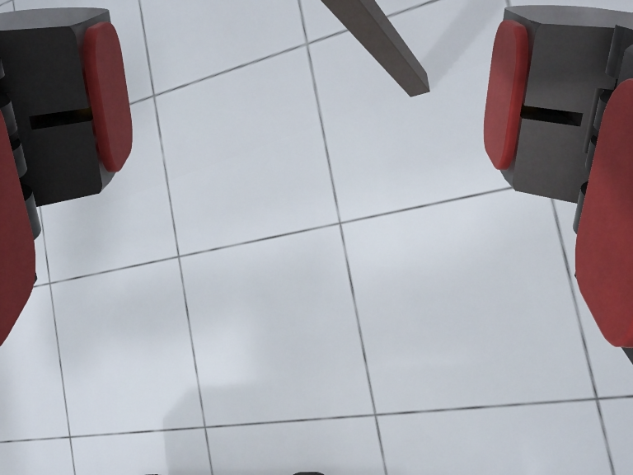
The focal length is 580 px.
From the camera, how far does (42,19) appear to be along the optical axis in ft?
0.437

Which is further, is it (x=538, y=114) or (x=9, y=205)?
(x=538, y=114)

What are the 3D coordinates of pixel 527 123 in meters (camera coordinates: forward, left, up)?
(0.131, -0.048, 0.026)

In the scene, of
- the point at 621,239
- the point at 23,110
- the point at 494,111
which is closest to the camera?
the point at 621,239

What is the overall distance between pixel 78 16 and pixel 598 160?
12.0 centimetres

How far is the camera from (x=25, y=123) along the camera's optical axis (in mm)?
123

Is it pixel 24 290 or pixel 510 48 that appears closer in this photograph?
pixel 24 290

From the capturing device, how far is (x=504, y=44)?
14.0 cm

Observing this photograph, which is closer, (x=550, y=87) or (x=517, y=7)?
(x=550, y=87)

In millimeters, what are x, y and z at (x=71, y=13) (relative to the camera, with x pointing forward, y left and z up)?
(145, 62, 56)

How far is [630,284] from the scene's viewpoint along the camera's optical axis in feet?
0.244

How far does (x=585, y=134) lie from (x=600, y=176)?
4.3 centimetres

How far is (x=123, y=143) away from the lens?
0.150m

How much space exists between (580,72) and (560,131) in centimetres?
1.3

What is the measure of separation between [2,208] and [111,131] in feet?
0.192

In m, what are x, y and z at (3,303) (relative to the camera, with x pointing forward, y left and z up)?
(0.083, 0.045, -0.009)

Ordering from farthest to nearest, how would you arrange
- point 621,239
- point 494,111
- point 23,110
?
point 494,111 > point 23,110 > point 621,239

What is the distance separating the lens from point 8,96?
0.119 meters

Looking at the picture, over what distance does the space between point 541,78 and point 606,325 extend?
6.5 cm

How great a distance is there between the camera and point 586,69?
120mm

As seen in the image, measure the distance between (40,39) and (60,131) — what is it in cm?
1.9

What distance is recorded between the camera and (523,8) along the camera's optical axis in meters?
0.152

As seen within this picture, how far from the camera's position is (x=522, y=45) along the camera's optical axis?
0.128 metres
